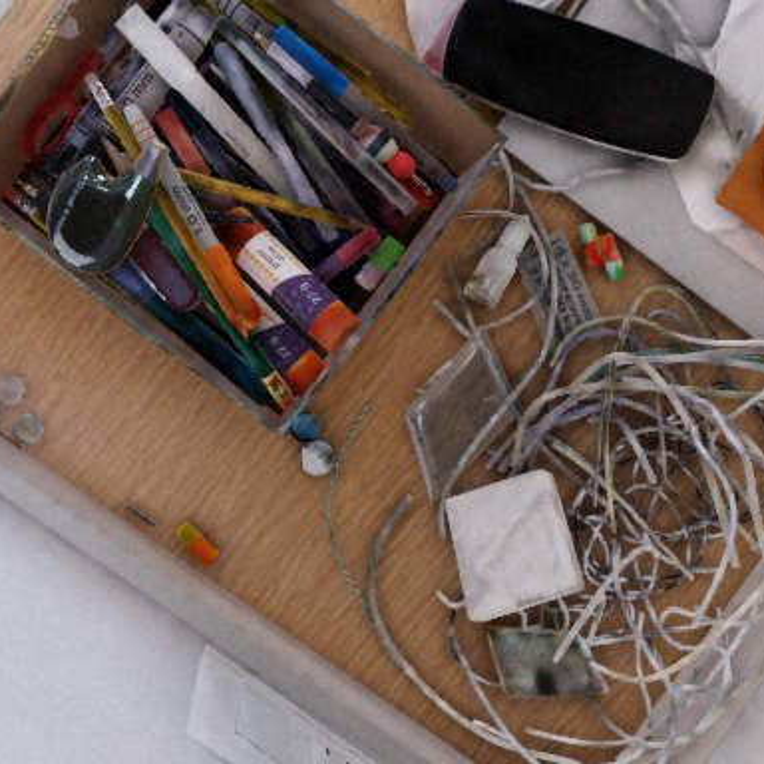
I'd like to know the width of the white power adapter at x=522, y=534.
around 7.0 cm
